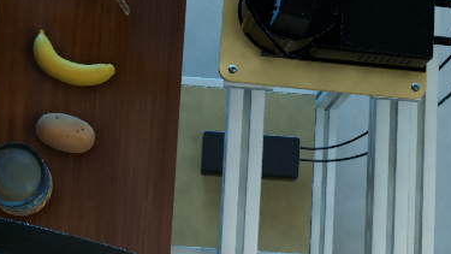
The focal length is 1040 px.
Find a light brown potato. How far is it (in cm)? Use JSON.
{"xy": [64, 127], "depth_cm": 105.3}
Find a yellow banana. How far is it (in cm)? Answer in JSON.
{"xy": [49, 63], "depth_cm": 107.3}
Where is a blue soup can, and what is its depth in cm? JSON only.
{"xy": [24, 178], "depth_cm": 100.5}
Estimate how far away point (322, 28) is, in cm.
98.4
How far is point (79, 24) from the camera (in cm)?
111.1
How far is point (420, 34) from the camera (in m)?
1.032
